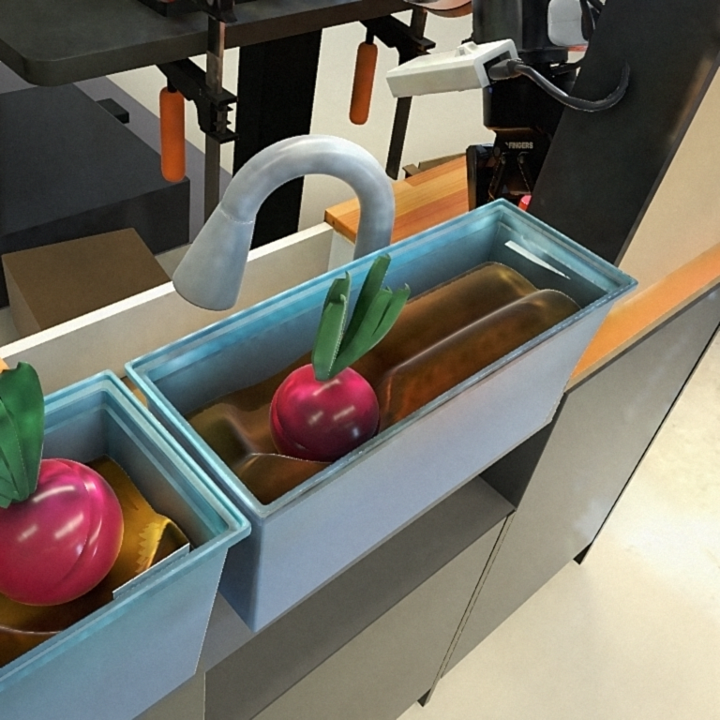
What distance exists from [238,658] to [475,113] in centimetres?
196.5

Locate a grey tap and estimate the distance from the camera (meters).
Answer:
(206, 287), 0.437 meters

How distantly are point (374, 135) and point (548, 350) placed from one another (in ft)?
5.810

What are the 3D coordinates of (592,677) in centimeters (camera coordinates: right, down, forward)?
(30.9, 42.1, 107.3)

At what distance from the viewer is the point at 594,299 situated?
0.461 metres

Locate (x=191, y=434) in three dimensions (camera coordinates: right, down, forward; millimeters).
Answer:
(-68, 30, 326)

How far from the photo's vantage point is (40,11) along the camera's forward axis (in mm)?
679

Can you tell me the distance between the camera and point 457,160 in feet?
2.840

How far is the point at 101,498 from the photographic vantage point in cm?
30.1

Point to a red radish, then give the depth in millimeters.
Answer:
(323, 406), 351 millimeters

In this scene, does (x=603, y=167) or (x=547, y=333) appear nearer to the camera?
(x=547, y=333)

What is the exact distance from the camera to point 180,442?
0.346 m

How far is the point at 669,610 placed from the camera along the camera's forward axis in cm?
116.8

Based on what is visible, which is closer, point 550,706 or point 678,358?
point 678,358

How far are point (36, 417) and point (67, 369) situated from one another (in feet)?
1.242

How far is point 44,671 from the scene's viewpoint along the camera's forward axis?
26.7 cm

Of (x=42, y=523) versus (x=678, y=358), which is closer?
(x=42, y=523)

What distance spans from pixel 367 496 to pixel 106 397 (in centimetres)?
12.6

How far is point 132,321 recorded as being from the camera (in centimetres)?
65.3
